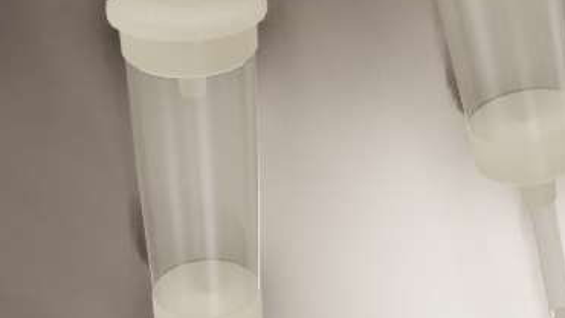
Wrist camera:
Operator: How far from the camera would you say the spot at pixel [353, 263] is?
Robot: roughly 14.6 cm
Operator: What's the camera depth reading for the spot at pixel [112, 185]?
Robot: roughly 14.0 cm
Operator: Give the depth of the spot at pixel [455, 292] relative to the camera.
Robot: roughly 14.8 cm
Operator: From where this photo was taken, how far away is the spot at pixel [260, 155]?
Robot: roughly 13.8 cm
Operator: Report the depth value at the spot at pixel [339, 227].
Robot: roughly 14.3 cm
